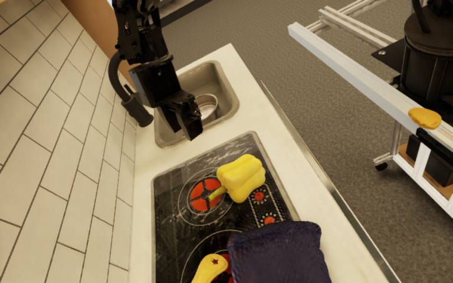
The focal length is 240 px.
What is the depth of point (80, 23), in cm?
51.3
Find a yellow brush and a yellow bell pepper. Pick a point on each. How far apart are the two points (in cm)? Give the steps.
Yellow brush: pixel (207, 265), depth ~ 27.9 cm
Yellow bell pepper: pixel (245, 173), depth ~ 29.7 cm
Offset in the image plane ~ 11.2 cm
Depth offset = 29.7 - 27.9 = 1.8 cm
Straight-line distance = sqrt(offset in the image plane**2 + depth offset**2) = sqrt(11.2**2 + 1.8**2) = 11.3 cm
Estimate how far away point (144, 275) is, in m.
0.31
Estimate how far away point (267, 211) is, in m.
0.30
